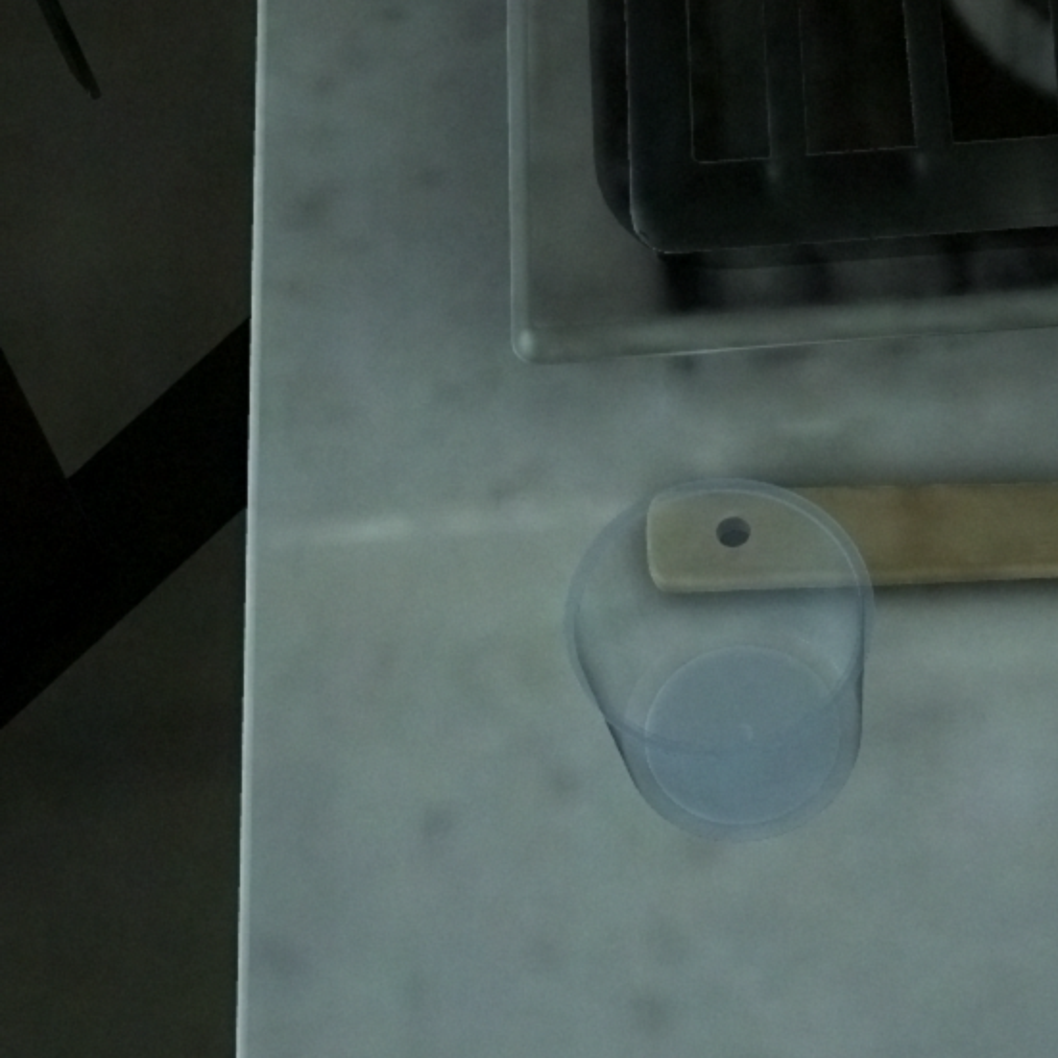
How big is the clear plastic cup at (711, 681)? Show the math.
Actual span ~ 8.5 cm
Edges: (693, 832), (736, 478)
Span in the image = sqrt((736 - 693)**2 + (832 - 478)**2) = 357 px
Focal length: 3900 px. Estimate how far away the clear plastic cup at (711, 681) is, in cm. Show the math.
Depth = focal length * actual span / span in the image = 3900 * 8.5 / 357 = 92.9 cm
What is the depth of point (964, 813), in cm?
90.8
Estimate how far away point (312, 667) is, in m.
0.939
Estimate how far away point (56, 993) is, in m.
1.925
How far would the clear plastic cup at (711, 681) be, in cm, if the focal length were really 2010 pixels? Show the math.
Depth = focal length * actual span / span in the image = 2010 * 8.5 / 357 = 47.9 cm
